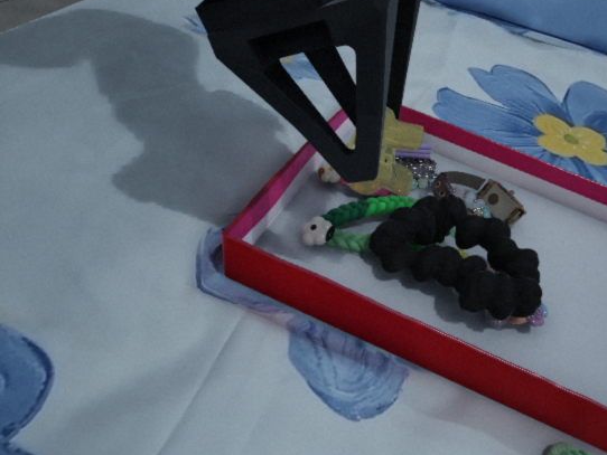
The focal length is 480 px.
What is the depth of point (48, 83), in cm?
27.6
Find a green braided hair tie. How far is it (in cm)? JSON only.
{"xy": [321, 233], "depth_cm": 27.4}
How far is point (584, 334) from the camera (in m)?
0.283
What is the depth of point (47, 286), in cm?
20.1
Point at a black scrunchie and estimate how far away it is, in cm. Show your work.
Position in the image: (472, 273)
Endpoints: (388, 217), (542, 293)
Size in the image = sqrt((542 - 388)^2 + (293 - 217)^2) = 172 px
Real size: about 9.1 cm
Distance = focal length * real size / size in the image = 480 * 9.1 / 172 = 25.4 cm
